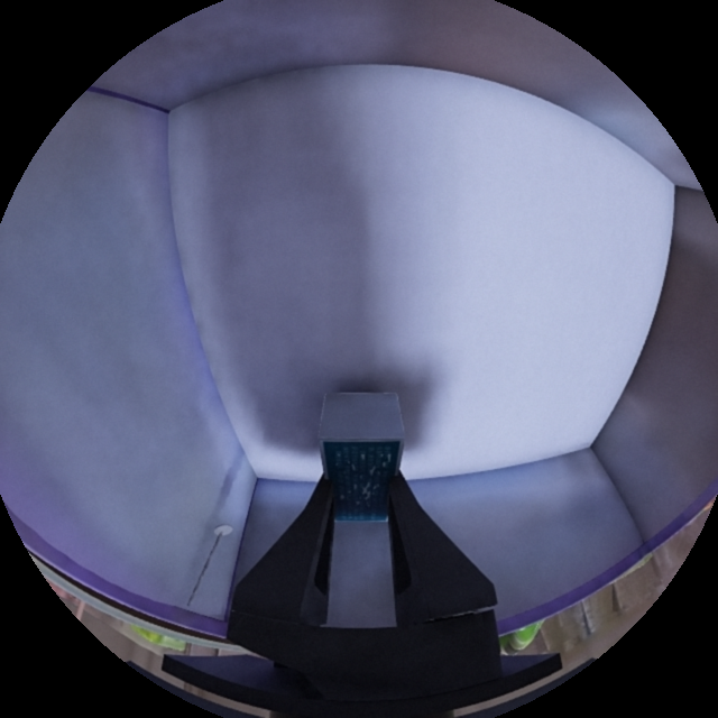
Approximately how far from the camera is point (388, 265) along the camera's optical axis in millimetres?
98

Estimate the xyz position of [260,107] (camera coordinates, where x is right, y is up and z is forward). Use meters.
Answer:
(-0.037, 0.095, 0.062)

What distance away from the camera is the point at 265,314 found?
0.11 meters

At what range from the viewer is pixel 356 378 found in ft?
0.41

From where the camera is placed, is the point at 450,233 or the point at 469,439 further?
the point at 469,439

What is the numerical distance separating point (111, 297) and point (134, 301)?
0.036 feet

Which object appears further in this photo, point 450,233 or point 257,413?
point 257,413

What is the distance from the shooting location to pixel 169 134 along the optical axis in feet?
0.20

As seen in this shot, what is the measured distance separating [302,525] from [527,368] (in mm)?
131

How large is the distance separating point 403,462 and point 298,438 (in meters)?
0.07

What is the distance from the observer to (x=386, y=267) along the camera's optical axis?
0.10m

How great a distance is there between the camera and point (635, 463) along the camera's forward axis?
0.11 meters

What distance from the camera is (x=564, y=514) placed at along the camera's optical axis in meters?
0.13

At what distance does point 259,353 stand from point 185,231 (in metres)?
0.07

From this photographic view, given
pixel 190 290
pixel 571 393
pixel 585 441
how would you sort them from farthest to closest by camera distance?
pixel 585 441 → pixel 571 393 → pixel 190 290

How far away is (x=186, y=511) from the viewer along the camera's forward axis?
0.10 metres

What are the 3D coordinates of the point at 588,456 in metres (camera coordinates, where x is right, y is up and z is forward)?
(0.206, -0.087, 0.162)
